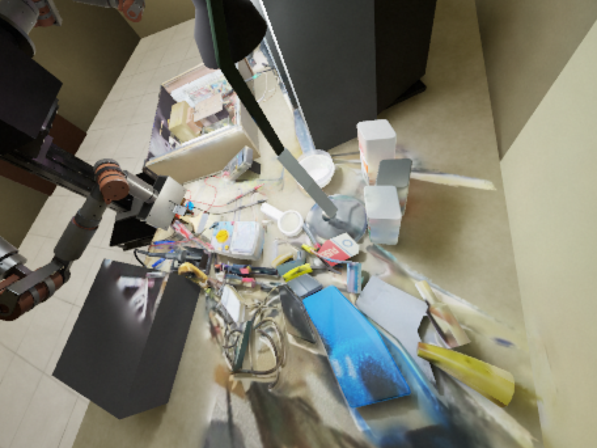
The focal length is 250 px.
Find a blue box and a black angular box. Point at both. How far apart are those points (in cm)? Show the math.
Blue box: at (352, 346), depth ≈ 50.4 cm
Black angular box: at (135, 346), depth ≈ 57.4 cm
Offset in the image plane ≈ 47.8 cm
Depth offset = 57.4 − 50.4 = 7.0 cm
Straight-line distance = √(offset in the image plane² + depth offset²) = √(47.8² + 7.0²) = 48.3 cm
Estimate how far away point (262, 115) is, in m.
0.424
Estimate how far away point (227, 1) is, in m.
0.355
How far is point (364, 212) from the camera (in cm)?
62.0
